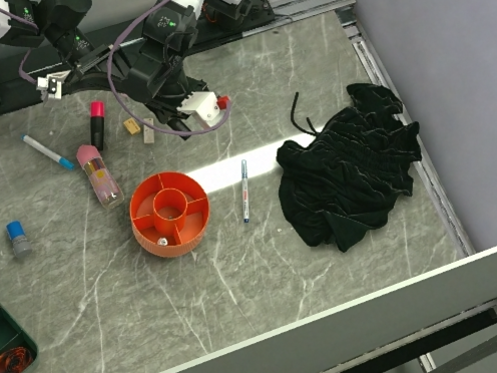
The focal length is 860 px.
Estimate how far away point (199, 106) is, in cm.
149.4
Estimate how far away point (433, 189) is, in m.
1.822
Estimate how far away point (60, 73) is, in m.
1.550
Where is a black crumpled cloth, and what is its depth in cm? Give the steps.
Position in the image: (381, 150)
Opposite edges: (345, 107), (355, 243)
Span in pixels = √((355 - 345)² + (243 - 107)²) = 136 px
Physical span ≈ 28.9 cm
Depth = focal length · physical span / span in pixels = 860 · 28.9 / 136 = 182.8 cm
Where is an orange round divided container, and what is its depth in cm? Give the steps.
Position in the image: (153, 223)
Opposite edges: (169, 171), (169, 256)
Span in pixels = 256 - 171 = 85 px
Physical span ≈ 16.1 cm
Depth = focal length · physical span / span in pixels = 860 · 16.1 / 85 = 162.9 cm
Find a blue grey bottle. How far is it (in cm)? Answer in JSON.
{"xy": [20, 251], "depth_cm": 162.3}
